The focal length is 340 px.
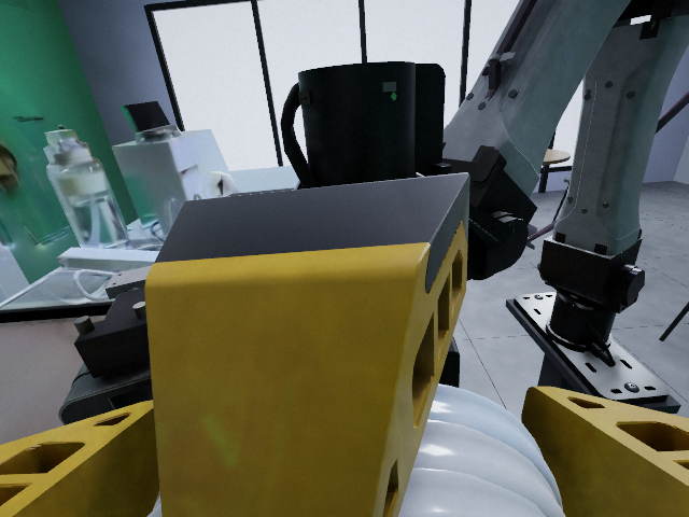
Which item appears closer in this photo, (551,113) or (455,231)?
(455,231)

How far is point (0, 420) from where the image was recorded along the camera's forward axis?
0.410 metres

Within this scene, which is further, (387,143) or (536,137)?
(536,137)

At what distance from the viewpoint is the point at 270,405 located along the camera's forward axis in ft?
0.110

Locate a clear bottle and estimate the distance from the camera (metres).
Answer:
[78,171], 0.732 metres

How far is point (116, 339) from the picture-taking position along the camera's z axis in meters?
0.106

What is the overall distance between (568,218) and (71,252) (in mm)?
895

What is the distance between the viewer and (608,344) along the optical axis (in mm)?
402

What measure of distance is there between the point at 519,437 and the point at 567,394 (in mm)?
35

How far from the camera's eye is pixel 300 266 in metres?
0.039

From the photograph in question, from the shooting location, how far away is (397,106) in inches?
5.98

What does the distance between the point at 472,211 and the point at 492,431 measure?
143 mm

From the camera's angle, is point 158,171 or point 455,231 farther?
point 158,171

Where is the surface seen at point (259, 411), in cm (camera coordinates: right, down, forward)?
(-0.8, 1.5, 3.4)

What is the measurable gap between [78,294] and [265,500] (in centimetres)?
80.0

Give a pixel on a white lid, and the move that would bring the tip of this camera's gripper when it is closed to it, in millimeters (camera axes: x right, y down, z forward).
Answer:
[495, 423], offset (24, -13, -35)

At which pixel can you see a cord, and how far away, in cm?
(85, 271), 60.4 cm

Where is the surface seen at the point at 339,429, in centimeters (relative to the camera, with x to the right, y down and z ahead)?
(0.0, 1.6, 3.2)

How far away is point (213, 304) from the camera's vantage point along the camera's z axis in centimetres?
3.8

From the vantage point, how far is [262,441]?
0.033 meters
